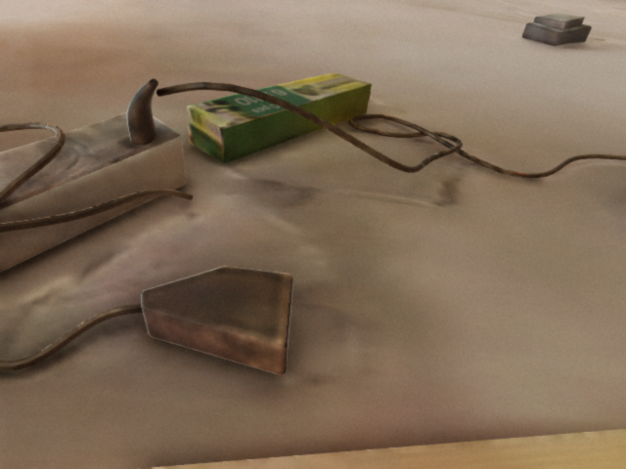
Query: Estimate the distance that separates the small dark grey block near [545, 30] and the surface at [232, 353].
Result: 38.5 inches
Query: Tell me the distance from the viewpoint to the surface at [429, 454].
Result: 6.2 inches
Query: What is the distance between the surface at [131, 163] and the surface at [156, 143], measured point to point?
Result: 0.9 inches
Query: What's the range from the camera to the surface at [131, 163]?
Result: 10.8 inches
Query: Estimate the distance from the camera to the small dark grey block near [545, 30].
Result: 34.5 inches
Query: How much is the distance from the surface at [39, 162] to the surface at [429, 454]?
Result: 9.7 inches
